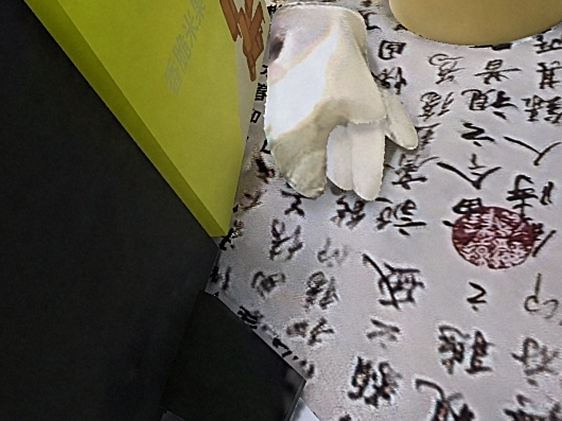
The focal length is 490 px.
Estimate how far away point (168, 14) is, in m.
0.261
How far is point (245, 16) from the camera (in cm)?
37.8
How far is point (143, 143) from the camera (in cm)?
24.8
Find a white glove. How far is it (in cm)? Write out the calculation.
Location: (314, 73)
Edge pixels: (265, 132), (374, 81)
Size in the image = sqrt((374 - 265)^2 + (132 - 81)^2) = 120 px
True size ≈ 8.1 cm
Distance from the camera = focal length * true size / size in the image = 490 * 8.1 / 120 = 33.1 cm
